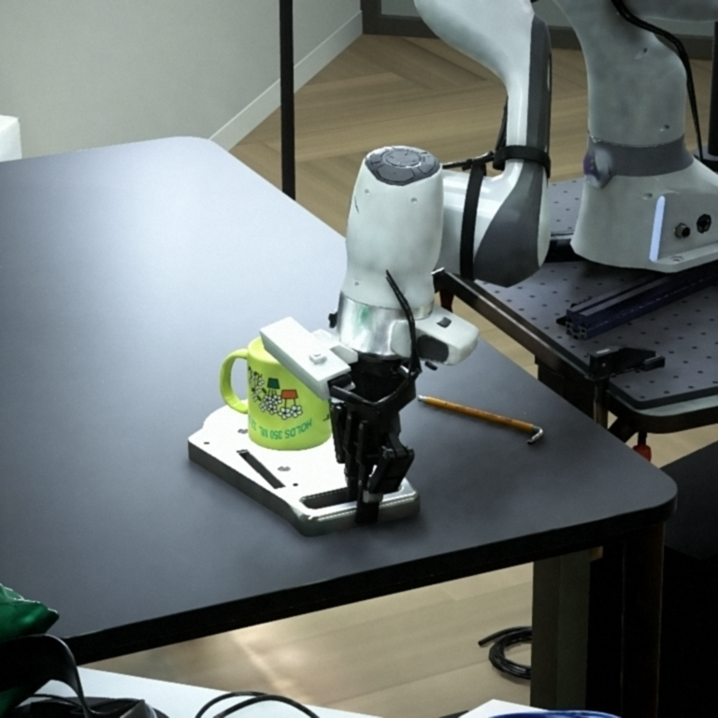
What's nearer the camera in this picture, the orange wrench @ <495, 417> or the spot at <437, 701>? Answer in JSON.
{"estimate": "orange wrench @ <495, 417>"}

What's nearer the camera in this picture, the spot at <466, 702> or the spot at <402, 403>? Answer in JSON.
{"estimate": "spot at <402, 403>"}

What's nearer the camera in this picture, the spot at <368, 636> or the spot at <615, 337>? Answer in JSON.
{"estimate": "spot at <615, 337>"}

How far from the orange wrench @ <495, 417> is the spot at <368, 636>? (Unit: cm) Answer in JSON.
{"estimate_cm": 120}

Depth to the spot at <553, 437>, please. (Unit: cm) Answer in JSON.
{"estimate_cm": 258}

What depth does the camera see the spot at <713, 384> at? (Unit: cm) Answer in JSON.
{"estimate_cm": 266}

